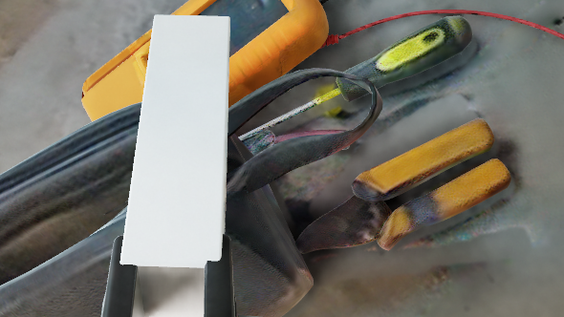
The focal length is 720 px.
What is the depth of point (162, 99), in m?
0.19
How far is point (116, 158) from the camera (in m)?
0.40
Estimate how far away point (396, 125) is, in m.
0.50
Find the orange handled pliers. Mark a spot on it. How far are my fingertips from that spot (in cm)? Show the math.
Where the fingertips would meet: pixel (174, 265), depth ≈ 17.3 cm
Orange handled pliers: pixel (370, 186), depth ≈ 46.5 cm
Forward = object depth − fingertip depth = 46.5 − 17.3 = 29.2 cm
Right of the fingertips ≈ 11.3 cm
Down from the fingertips ≈ -3.4 cm
Straight-line distance = √(forward² + right² + down²) = √(29.2² + 11.3² + (-3.4)²) = 31.5 cm
